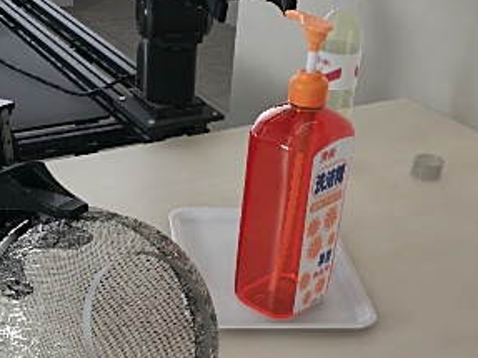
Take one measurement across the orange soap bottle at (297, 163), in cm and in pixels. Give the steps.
True size ≈ 28.9 cm
Opposite edges: (271, 317), (322, 18)
Apparent size = √((322 - 271)² + (317 - 18)²) = 303 px
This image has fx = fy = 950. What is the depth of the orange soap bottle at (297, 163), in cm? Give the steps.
Distance from the camera = focal length × true size / apparent size = 950 × 28.9 / 303 = 90.6 cm
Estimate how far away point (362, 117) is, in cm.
144.1
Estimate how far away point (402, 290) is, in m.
1.021
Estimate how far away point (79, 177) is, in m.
1.234
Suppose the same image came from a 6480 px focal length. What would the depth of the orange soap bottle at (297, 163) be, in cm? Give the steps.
Distance from the camera = focal length × true size / apparent size = 6480 × 28.9 / 303 = 618.1 cm
